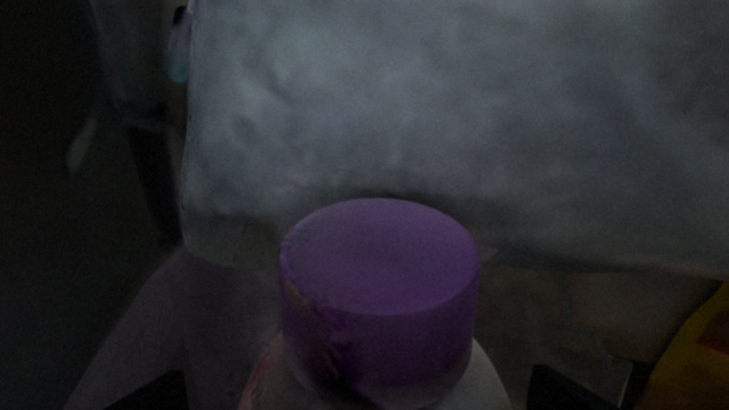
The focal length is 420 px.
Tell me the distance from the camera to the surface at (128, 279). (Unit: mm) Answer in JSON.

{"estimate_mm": 315}

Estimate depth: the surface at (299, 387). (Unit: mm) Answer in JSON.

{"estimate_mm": 99}

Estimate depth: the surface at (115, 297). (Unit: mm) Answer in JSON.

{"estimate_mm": 305}

